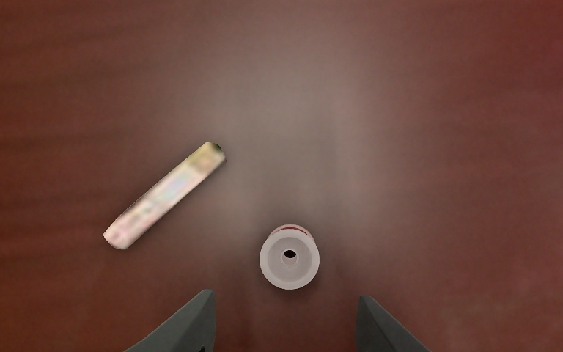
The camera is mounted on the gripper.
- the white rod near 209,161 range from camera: 18 cm.
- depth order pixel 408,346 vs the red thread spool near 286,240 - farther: The red thread spool near 286,240.
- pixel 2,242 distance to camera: 19 cm.
